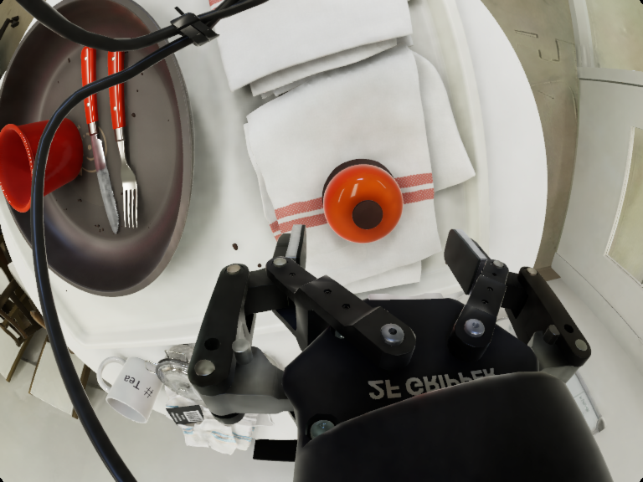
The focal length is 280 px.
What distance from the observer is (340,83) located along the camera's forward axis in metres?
0.18

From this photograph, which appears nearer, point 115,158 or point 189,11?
point 189,11

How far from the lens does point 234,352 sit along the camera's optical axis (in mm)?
73

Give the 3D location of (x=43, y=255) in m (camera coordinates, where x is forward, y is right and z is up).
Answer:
(0.054, -0.086, -0.005)

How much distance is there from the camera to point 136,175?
0.23 meters

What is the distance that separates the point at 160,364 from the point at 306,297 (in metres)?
0.36

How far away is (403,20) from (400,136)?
96mm

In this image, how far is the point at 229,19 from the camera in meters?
0.16

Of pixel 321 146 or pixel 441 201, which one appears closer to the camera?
pixel 321 146

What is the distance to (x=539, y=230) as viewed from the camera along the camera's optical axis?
268 mm

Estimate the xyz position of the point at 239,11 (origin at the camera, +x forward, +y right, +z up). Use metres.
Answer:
(0.076, -0.031, 0.088)

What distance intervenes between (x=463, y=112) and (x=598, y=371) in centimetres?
119.6

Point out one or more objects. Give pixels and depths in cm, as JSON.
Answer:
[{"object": "red handled knife", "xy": [111, 204], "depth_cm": 23.9}, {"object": "white mug", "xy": [132, 377], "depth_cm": 34.2}, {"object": "black tag", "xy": [181, 418], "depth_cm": 38.6}, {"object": "red handled cutlery", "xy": [120, 134], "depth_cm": 20.1}]

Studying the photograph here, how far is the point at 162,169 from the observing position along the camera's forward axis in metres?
0.23

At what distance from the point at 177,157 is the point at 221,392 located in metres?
0.23

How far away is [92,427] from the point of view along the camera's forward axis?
0.122 feet

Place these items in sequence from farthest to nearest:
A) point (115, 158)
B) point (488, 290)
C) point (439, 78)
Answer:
point (115, 158), point (439, 78), point (488, 290)

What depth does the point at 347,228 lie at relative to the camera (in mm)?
212
